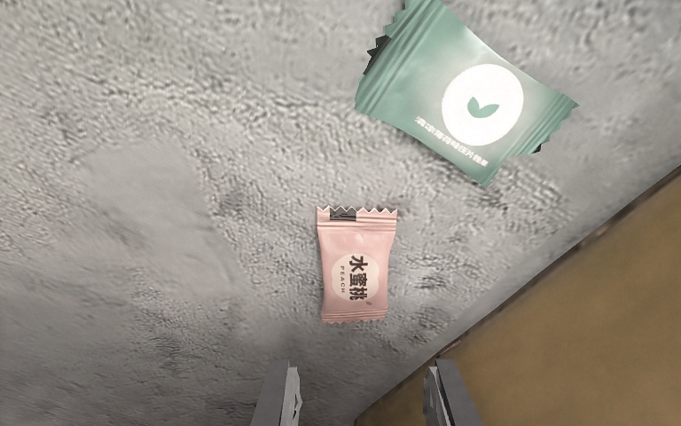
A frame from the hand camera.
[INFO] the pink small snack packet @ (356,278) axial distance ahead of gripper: 0.030 metres
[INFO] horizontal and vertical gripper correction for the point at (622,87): 0.058 metres to the right, then 0.068 metres up
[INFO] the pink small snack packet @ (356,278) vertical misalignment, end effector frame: 0.011 metres up
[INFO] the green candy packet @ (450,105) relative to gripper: 0.019 metres to the right, then 0.065 metres up, then 0.019 metres forward
